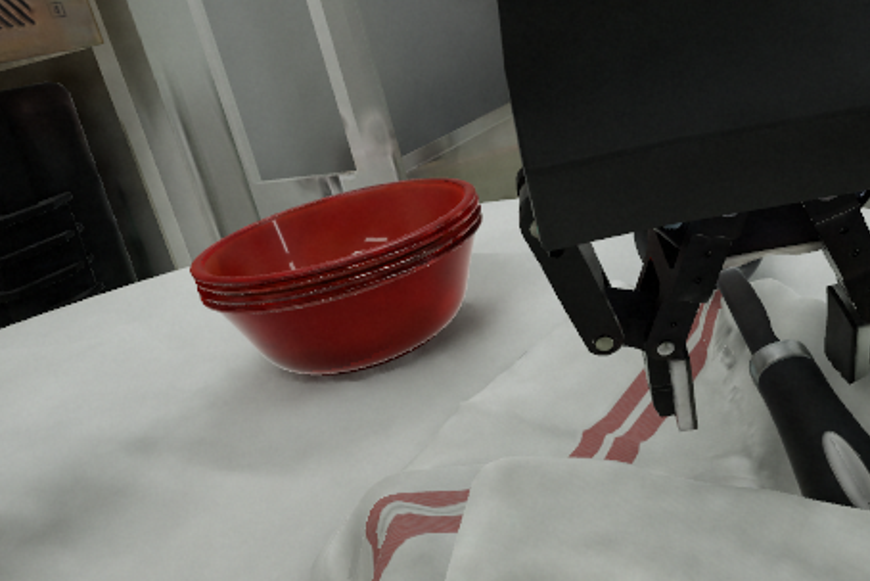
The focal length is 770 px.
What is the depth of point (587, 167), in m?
0.093
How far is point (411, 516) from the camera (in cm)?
21.5
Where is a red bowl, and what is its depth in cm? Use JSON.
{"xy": [328, 248], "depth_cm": 50.5}
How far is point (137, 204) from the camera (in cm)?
100.1
